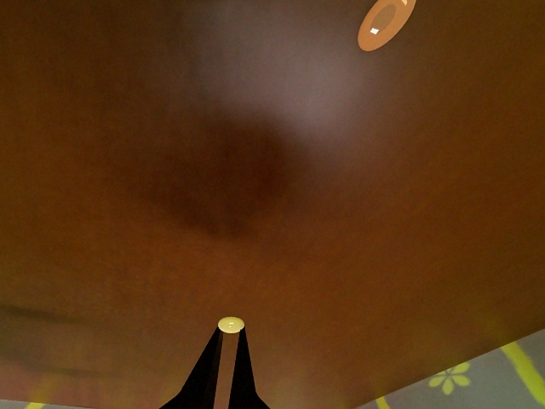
**Assess if the point at column 448, row 124 is at a larger distance from the camera than the point at column 405, row 282. True or false?**
false

**Assess if the point at column 20, row 169 is at a larger distance from the camera than the point at column 407, row 377. True or false?**
false

**Assess if the point at column 397, row 329 is at a larger distance from the camera than the point at column 358, row 113. True or false?**
true

